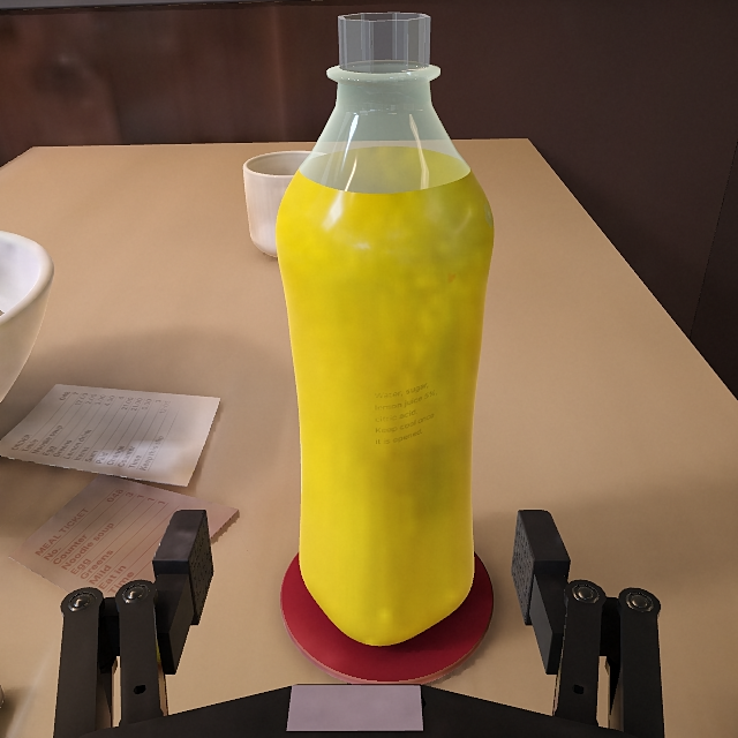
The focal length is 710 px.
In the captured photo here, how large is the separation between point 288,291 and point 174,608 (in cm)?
10.9

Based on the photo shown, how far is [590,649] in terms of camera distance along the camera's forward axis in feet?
0.404

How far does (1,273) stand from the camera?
1.380ft

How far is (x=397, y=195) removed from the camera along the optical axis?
0.192 m

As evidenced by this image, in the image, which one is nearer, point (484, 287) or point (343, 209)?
point (343, 209)

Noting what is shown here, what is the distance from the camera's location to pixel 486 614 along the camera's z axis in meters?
0.296

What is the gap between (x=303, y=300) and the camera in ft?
0.694

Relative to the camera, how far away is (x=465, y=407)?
24.1 cm

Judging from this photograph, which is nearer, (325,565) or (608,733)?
(608,733)

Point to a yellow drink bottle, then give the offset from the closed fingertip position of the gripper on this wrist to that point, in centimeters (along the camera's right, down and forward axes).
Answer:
(382,153), offset (0.5, -9.9, 3.1)

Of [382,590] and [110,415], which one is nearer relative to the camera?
[382,590]

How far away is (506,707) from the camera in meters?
0.109

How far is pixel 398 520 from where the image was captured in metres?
0.246

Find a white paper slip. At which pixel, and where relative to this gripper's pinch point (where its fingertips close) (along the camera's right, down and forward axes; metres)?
(73, 435), offset (-0.171, -0.001, 0.249)

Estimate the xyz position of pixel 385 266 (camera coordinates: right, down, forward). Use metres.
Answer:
(0.005, -0.028, 0.193)

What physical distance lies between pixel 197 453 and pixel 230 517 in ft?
0.187

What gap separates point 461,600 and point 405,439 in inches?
3.72

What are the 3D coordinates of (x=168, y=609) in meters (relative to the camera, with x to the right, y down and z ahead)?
(-0.039, 0.047, 0.136)

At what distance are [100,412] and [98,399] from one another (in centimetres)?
1.5
